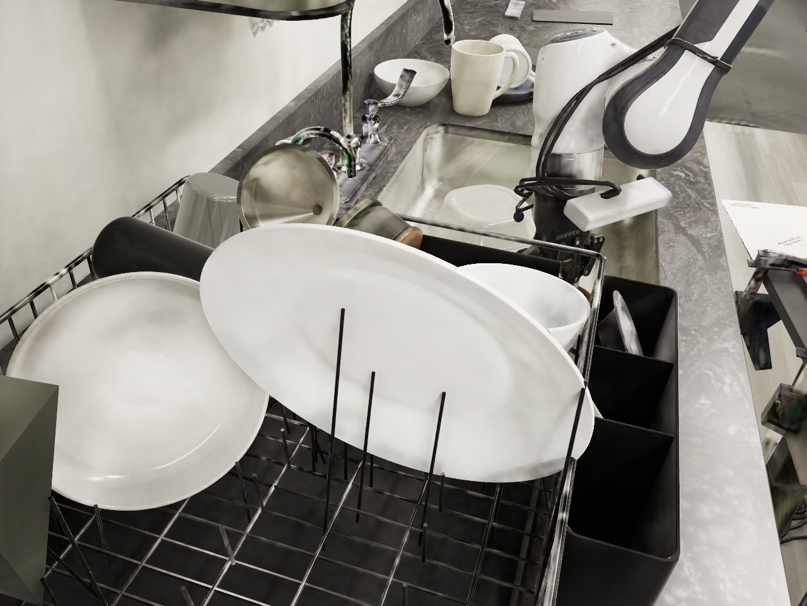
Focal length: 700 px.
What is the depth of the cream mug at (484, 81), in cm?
123.9
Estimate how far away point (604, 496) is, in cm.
47.3
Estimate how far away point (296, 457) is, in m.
0.594
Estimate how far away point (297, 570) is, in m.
0.508
